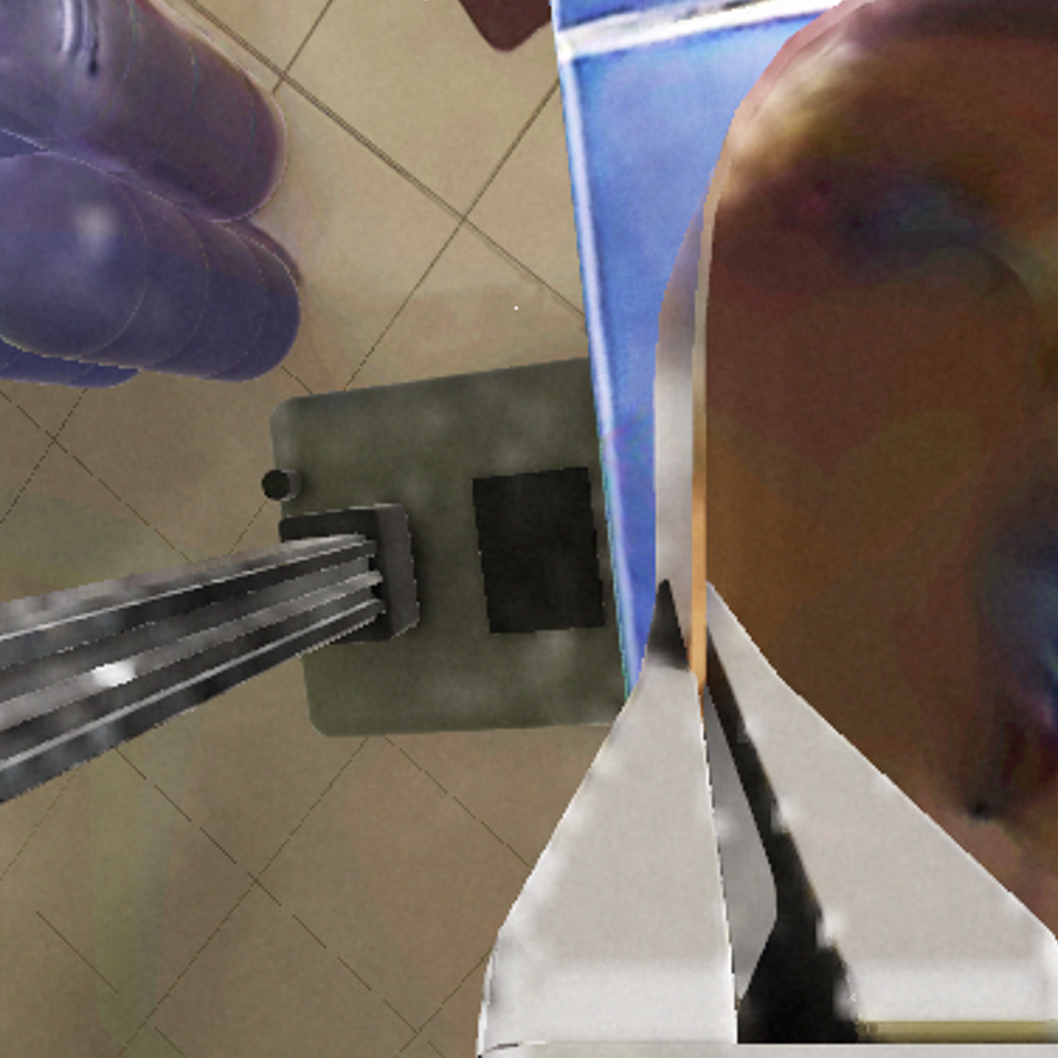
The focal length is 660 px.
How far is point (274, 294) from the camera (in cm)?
98.9
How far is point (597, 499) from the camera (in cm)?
81.2
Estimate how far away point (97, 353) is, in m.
0.801
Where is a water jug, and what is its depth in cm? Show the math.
Location: (108, 294)
Opposite edges: (58, 356), (137, 185)
Size in pixels = √((137 − 58)² + (356 − 185)²) = 188 px
Real size ≈ 22.3 cm
Depth = focal length × real size / size in pixels = 660 × 22.3 / 188 = 78.3 cm
